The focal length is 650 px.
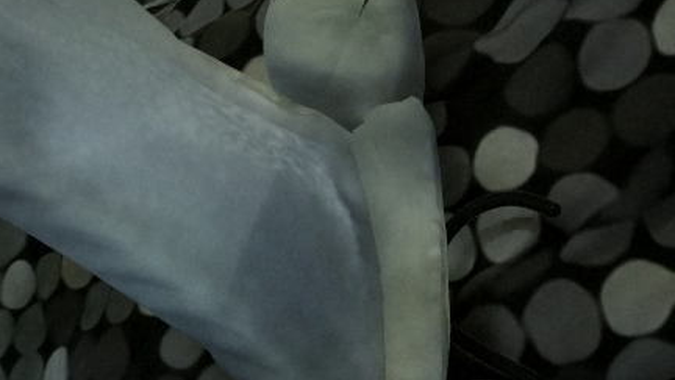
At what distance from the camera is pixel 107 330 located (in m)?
0.354

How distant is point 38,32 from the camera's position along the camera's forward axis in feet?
0.506

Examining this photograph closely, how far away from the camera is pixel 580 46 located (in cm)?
26.6

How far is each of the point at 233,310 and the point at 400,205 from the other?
0.201ft

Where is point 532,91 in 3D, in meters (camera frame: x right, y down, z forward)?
(0.081, -0.041, 0.274)

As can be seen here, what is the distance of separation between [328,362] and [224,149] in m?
0.059

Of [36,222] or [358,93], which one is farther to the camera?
[358,93]

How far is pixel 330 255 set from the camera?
17.0 cm

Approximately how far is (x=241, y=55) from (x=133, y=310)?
6.35 inches

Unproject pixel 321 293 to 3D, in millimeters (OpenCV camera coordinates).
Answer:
(-4, 26, 164)

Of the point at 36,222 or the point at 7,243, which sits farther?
the point at 7,243

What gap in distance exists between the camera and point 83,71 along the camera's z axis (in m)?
0.154

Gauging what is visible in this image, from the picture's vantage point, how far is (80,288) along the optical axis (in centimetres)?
38.5

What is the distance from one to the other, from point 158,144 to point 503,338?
0.156 meters

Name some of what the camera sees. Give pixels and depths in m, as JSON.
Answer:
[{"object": "cream cloth", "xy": [21, 88], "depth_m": 0.142}]

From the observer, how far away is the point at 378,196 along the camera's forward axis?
0.616 feet

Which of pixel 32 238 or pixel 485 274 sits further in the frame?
pixel 32 238

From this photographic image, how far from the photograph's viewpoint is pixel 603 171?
249 millimetres
